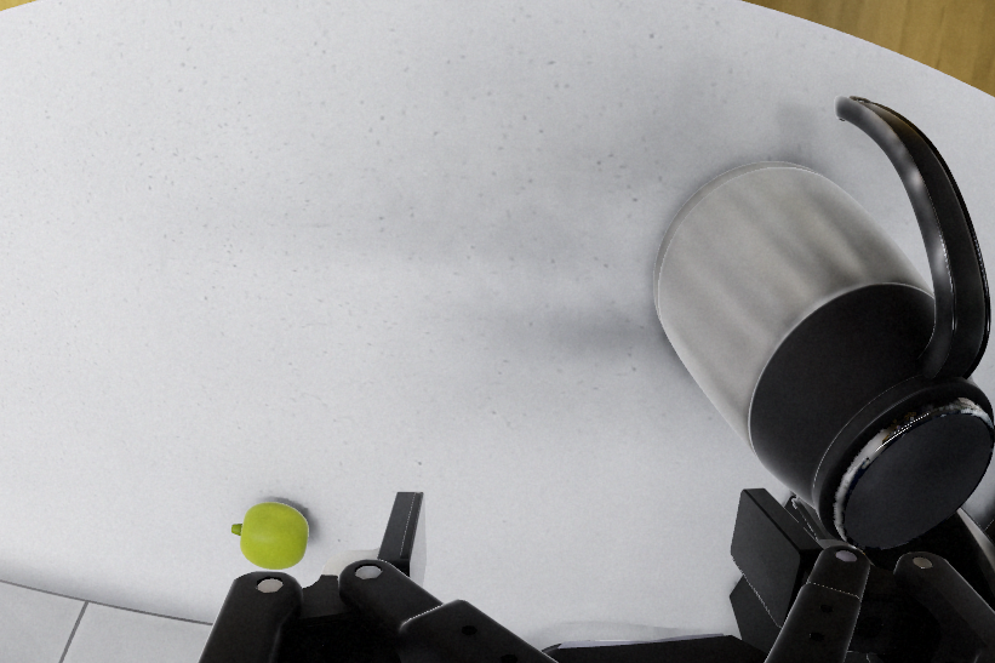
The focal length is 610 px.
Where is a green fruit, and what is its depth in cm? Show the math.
Location: (276, 529)
Opposite edges: (248, 509), (298, 562)
Size in pixels = sqrt((298 - 248)^2 + (562 - 509)^2) = 73 px
Physical size: about 6.0 cm
Depth = focal length * physical size / size in pixels = 610 * 6.0 / 73 = 50.1 cm
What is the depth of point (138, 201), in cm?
33.9
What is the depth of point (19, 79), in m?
0.28
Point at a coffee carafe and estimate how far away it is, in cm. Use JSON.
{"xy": [741, 291], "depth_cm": 26.3}
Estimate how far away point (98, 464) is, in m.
0.48
